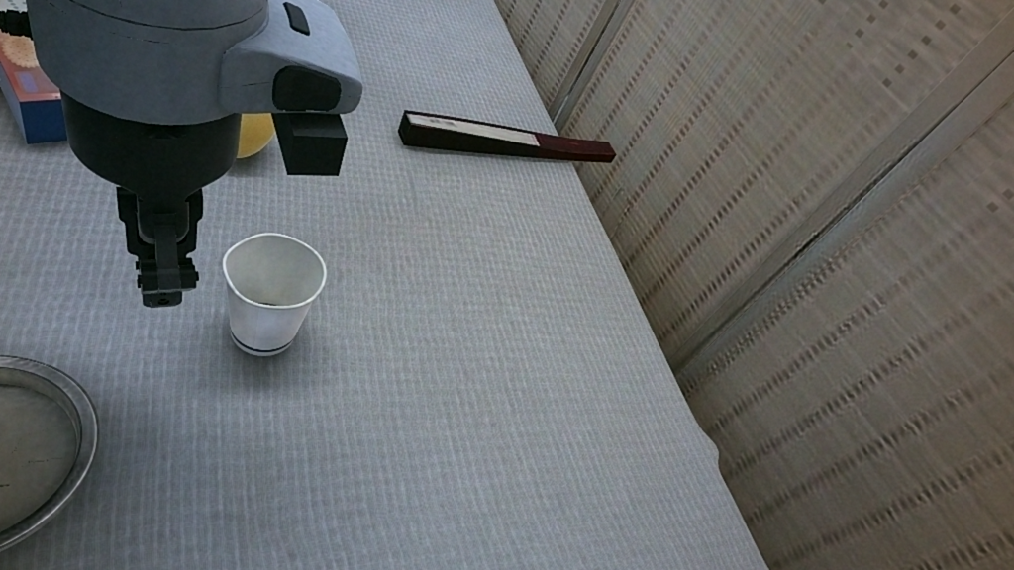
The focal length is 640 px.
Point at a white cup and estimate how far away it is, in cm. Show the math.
Location: (287, 285)
Edge pixels: (233, 340), (293, 237)
Span in the image = √((293 - 233)² + (340 - 237)²) = 119 px
Physical span ≈ 9.9 cm
Depth = focal length · physical span / span in the image = 640 · 9.9 / 119 = 53.2 cm
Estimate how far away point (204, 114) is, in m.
0.272
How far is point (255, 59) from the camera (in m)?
0.266
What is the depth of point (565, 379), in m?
0.646
